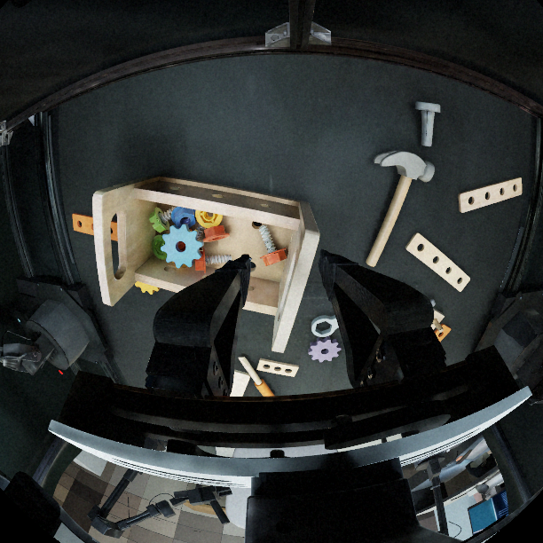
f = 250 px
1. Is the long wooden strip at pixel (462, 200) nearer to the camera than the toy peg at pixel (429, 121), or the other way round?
toy peg
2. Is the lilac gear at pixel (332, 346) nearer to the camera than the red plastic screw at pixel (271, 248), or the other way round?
red plastic screw
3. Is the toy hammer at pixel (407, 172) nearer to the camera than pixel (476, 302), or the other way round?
toy hammer at pixel (407, 172)
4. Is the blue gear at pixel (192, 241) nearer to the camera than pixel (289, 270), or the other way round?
pixel (289, 270)
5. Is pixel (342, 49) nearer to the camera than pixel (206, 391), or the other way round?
pixel (206, 391)
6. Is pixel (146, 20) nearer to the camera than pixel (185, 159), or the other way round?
pixel (146, 20)
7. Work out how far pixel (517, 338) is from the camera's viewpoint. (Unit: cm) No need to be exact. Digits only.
28
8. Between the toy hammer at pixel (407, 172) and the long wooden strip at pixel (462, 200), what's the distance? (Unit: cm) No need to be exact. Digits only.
12
